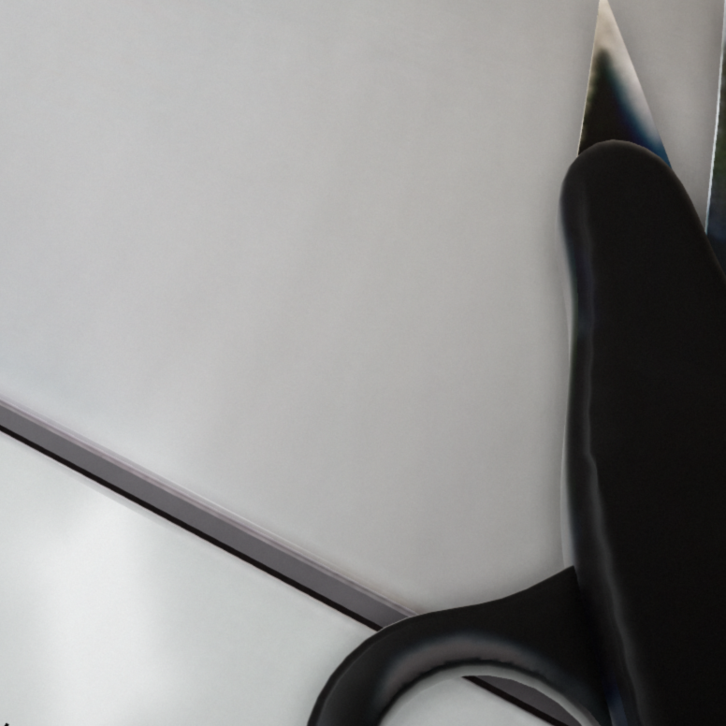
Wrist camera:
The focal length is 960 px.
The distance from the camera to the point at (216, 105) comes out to 11.3 cm.
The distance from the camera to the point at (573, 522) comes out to 7.8 cm.
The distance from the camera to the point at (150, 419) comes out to 9.6 cm.
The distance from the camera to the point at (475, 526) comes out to 8.9 cm.
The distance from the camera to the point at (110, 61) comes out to 11.6 cm.
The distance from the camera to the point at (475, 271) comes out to 10.1 cm.
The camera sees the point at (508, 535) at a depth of 8.9 cm.
